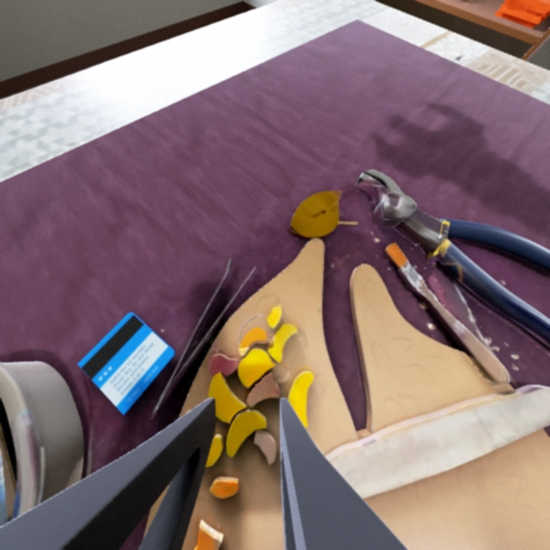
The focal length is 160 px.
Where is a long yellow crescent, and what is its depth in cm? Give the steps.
Position in the image: (224, 394)
Opposite edges: (210, 383), (234, 414)
Apparent size = √((234 - 210)² + (414 - 383)²) = 39 px
True size ≈ 2.5 cm
Distance from the camera = focal length × true size / apparent size = 160 × 2.5 / 39 = 10.3 cm
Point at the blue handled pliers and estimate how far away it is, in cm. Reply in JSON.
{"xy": [430, 229], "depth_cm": 15.4}
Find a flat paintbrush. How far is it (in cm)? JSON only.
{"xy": [410, 275], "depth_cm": 14.4}
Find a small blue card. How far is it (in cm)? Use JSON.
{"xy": [118, 354], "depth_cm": 12.5}
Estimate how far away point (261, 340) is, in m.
0.12
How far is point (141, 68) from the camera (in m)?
0.26
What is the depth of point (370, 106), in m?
0.23
